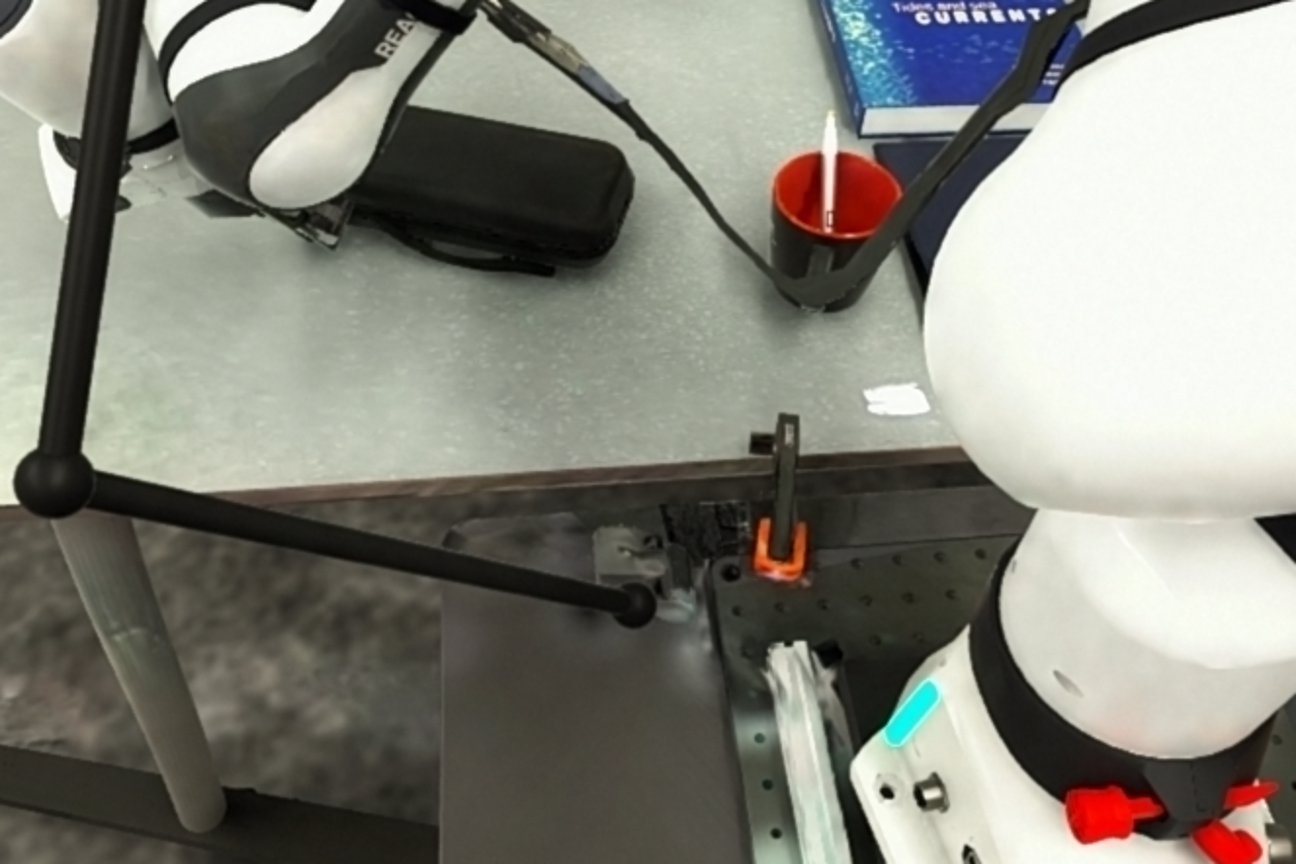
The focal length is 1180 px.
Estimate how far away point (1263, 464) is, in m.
0.287
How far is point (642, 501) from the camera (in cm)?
166.0
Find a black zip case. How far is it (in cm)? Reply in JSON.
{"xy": [485, 174], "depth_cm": 86.2}
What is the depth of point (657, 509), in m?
0.742
